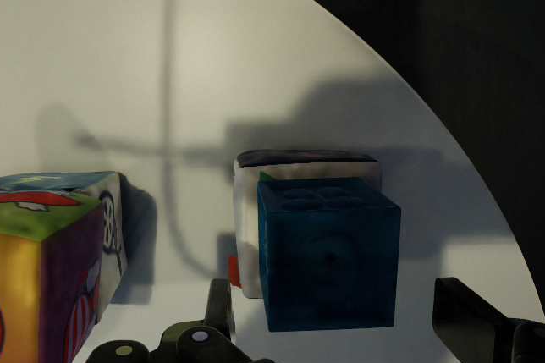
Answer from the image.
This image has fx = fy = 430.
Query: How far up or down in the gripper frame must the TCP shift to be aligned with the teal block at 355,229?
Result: Looks like 20 mm up.
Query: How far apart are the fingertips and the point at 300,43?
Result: roughly 183 mm
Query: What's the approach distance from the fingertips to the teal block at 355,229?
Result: 15 mm along the approach axis.
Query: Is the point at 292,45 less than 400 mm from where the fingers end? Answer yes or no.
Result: yes
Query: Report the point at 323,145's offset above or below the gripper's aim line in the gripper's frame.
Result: That's 41 mm up, gripper frame.
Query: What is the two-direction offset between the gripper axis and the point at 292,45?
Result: Shift 3 mm right and 109 mm up.
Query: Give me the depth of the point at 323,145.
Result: Roughly 301 mm from the viewpoint.
